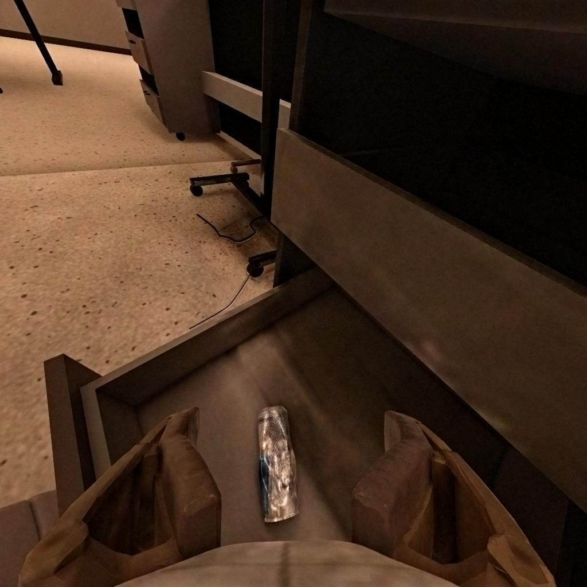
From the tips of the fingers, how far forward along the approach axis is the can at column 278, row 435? 0.214 metres.
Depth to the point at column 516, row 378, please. 0.157 metres.
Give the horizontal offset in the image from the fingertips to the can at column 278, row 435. 0.024 metres left.
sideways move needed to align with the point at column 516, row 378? 0.171 metres right.
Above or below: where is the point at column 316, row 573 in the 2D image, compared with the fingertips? Below.
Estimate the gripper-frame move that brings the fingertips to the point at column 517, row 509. 0.330 metres right; 0.209 metres down; 0.203 metres forward.
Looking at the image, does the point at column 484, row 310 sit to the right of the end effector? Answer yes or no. Yes.
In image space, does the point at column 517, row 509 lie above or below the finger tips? Below.
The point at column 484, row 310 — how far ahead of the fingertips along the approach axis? 0.018 metres.
